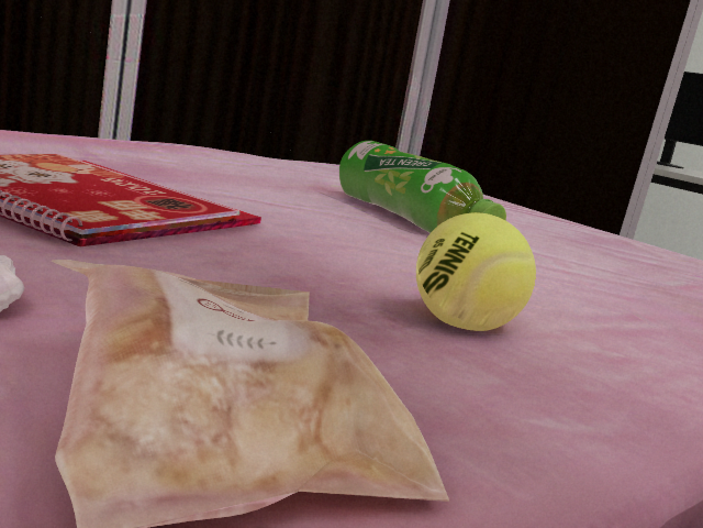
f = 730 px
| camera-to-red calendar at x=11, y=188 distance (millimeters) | 495 |
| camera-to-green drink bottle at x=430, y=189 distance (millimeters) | 658 |
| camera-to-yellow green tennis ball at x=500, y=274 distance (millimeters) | 382 |
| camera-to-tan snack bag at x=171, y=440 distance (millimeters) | 199 |
